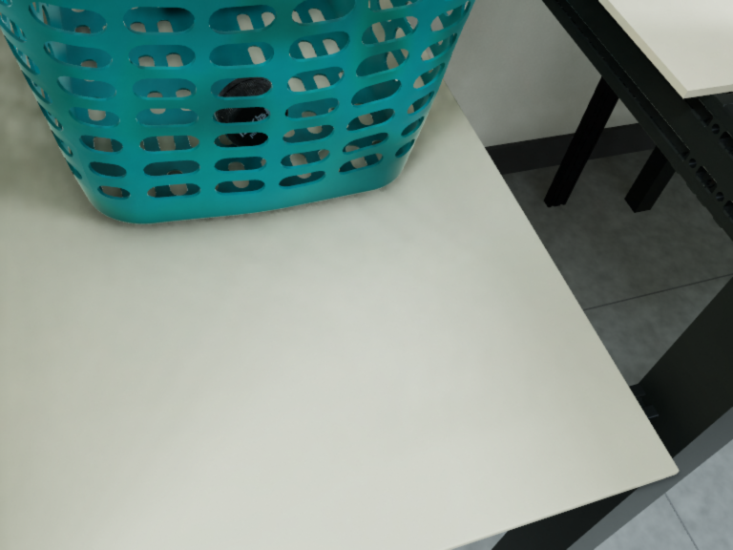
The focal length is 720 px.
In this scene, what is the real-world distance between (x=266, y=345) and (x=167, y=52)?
0.775 ft

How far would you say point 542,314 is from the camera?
15.65 inches

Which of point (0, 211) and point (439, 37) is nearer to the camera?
point (439, 37)

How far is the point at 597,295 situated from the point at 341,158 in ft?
3.457

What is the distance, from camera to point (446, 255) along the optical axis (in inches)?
16.31

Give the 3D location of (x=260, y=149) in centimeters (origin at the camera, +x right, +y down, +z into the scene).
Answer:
(-5.3, -6.3, 36.1)

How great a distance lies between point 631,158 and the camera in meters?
1.586

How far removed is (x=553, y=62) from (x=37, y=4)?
3.442 feet

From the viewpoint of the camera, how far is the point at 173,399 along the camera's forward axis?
1.116 ft

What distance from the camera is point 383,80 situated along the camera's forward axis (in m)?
0.349

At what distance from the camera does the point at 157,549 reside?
0.983 feet

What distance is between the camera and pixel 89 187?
372mm

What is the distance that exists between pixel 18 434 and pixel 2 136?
0.195 metres

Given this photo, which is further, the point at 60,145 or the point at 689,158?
the point at 60,145

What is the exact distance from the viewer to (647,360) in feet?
4.156

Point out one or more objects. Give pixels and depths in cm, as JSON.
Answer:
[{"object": "teal basket", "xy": [208, 43], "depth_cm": 29.3}]

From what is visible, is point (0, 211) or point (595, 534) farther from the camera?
point (595, 534)

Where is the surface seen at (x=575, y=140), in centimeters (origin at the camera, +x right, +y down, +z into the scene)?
(38.5, -24.6, 132.9)
